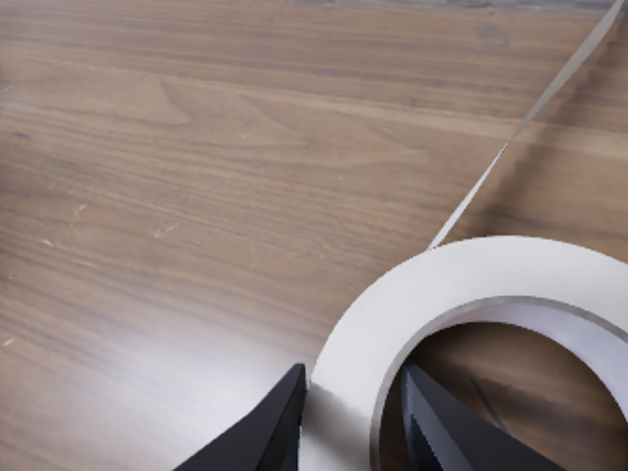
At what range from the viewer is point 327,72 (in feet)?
0.683

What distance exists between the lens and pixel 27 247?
0.675 feet

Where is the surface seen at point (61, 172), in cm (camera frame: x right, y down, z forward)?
(-14.6, -3.3, 22.4)

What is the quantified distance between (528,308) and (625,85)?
0.128 meters

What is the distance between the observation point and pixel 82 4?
0.289 m

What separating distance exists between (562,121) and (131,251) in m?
0.208

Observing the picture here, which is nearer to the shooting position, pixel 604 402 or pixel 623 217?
pixel 604 402

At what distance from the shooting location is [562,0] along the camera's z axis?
0.630 feet

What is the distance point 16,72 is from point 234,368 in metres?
0.268

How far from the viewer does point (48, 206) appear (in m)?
0.215

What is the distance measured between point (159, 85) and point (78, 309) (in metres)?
0.137

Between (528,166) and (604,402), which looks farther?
(528,166)

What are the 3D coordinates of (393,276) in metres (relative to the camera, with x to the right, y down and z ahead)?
(0.023, 0.013, 0.107)

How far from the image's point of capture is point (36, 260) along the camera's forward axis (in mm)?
200

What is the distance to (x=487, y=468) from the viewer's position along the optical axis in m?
0.052

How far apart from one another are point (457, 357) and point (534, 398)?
28 millimetres

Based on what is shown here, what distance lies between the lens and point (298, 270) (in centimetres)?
16.4

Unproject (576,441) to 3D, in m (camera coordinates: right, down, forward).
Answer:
(0.087, 0.069, 0.116)

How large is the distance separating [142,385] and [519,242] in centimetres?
15.7

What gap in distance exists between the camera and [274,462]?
0.211 feet
